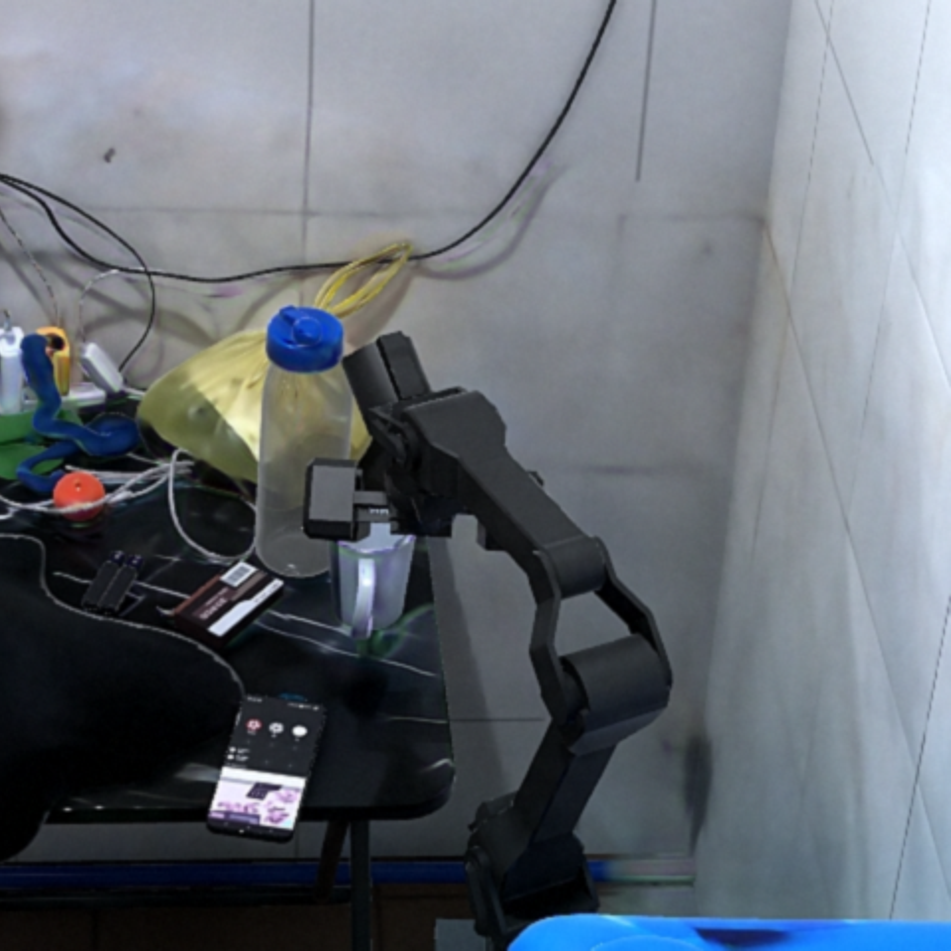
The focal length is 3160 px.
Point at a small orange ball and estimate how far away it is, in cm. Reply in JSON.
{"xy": [74, 490], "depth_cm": 286.5}
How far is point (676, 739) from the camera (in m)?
3.380
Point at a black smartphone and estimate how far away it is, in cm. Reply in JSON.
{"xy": [276, 751], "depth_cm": 263.8}
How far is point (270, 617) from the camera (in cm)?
279.2
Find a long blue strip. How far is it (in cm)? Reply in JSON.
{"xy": [117, 438], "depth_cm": 296.2}
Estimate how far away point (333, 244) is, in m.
2.976
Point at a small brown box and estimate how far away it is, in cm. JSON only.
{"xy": [246, 593], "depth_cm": 279.2}
